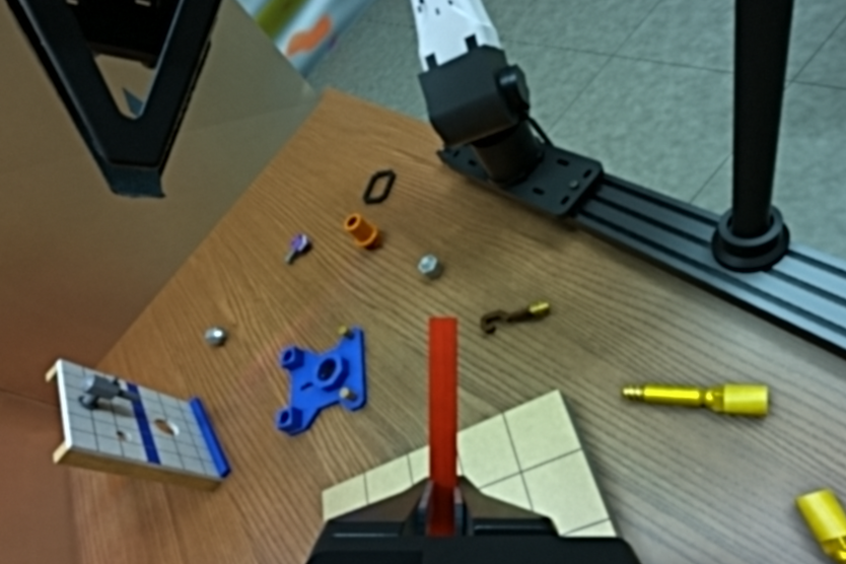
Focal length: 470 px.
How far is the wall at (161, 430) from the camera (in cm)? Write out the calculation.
Actual size ≈ 17.6 cm
Opposite edges: (63, 412), (218, 441)
Size in the image = sqrt((218 - 63)^2 + (441 - 412)^2) = 158 px
Distance = focal length * actual size / size in the image = 470 * 17.6 / 158 = 52.4 cm
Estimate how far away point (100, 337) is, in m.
0.88
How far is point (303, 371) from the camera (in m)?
0.59
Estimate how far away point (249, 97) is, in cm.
84.9
